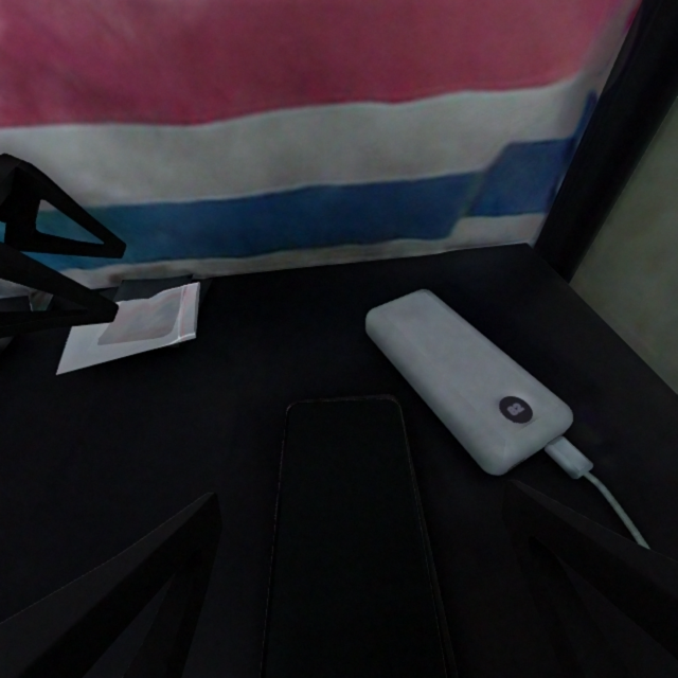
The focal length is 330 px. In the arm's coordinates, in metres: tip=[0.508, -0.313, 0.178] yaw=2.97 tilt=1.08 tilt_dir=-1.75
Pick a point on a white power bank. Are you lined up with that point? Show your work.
White power bank: at (494, 433)
Going straight down, the gripper lands at: (358, 556)
Error right in the picture ≈ 0.081 m
Error up in the picture ≈ 0.058 m
Picture right, in the arm's axes = (cos(yaw), sin(yaw)) = (cos(2.97), sin(2.97)) = (-0.985, 0.171)
Picture up, in the arm's axes = (-sin(yaw), cos(yaw)) = (-0.171, -0.985)
Move = error right × picture right + error up × picture up = 0.081 × (-0.985, 0.171) + 0.058 × (-0.171, -0.985) = (-0.090, -0.043) m
New position = tip + move = (0.508, -0.313) + (-0.090, -0.043) = (0.418, -0.356) m
Distance to move = √((-0.090)² + (-0.043)²) = 0.100 m
Lined up (within 0.02 m)? 0.100 ≥ 0.02, so no
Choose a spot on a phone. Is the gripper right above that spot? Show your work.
Phone: at (366, 624)
Going straight down, the gripper lands at: (358, 556)
Error right in the picture ≈ 0.002 m
Error up in the picture ≈ -0.024 m
Picture right, in the arm's axes = (cos(yaw), sin(yaw)) = (cos(2.97), sin(2.97)) = (-0.985, 0.171)
Picture up, in the arm's axes = (-sin(yaw), cos(yaw)) = (-0.171, -0.985)
Move = error right × picture right + error up × picture up = 0.002 × (-0.985, 0.171) + (-0.024) × (-0.171, -0.985) = (0.002, 0.024) m
New position = tip + move = (0.508, -0.313) + (0.002, 0.024) = (0.510, -0.289) m
Distance to move = √(0.002² + 0.024²) = 0.024 m
Lined up (within 0.02 m)? 0.024 ≥ 0.02, so no
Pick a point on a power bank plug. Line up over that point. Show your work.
Power bank plug: at (564, 447)
Going straight down, the gripper lands at: (358, 556)
Error right in the picture ≈ 0.125 m
Error up in the picture ≈ 0.053 m
Picture right, in the arm's axes = (cos(yaw), sin(yaw)) = (cos(2.97), sin(2.97)) = (-0.985, 0.171)
Picture up, in the arm's axes = (-sin(yaw), cos(yaw)) = (-0.171, -0.985)
Move = error right × picture right + error up × picture up = 0.125 × (-0.985, 0.171) + 0.053 × (-0.171, -0.985) = (-0.132, -0.031) m
New position = tip + move = (0.508, -0.313) + (-0.132, -0.031) = (0.376, -0.344) m
Distance to move = √((-0.132)² + (-0.031)²) = 0.136 m
Lined up already (within 0.02 m)? 0.136 ≥ 0.02, so no
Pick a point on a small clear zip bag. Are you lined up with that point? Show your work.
Small clear zip bag: at (126, 337)
Going straight down, the gripper lands at: (358, 556)
Error right in the picture ≈ -0.188 m
Error up in the picture ≈ 0.163 m
Picture right, in the arm's axes = (cos(yaw), sin(yaw)) = (cos(2.97), sin(2.97)) = (-0.985, 0.171)
Picture up, in the arm's axes = (-sin(yaw), cos(yaw)) = (-0.171, -0.985)
Move = error right × picture right + error up × picture up = -0.188 × (-0.985, 0.171) + 0.163 × (-0.171, -0.985) = (0.157, -0.193) m
New position = tip + move = (0.508, -0.313) + (0.157, -0.193) = (0.665, -0.506) m
Distance to move = √(0.157² + (-0.193)²) = 0.249 m
Lined up (within 0.02 m)? 0.249 ≥ 0.02, so no
